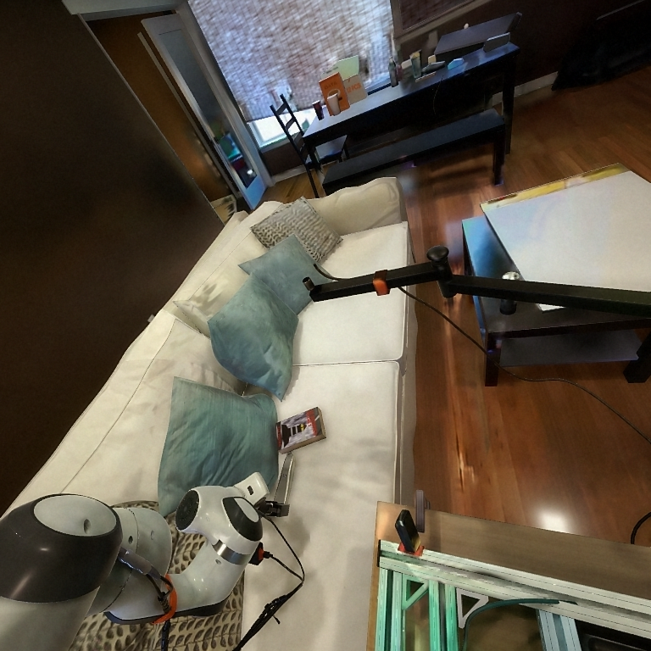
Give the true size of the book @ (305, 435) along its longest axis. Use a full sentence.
Lengthwise, the book @ (305, 435) comes in at around 177 mm.
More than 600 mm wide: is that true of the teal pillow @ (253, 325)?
Nope
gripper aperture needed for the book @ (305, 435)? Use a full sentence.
From the image, the width of the book @ (305, 435) is estimated at 109 mm.
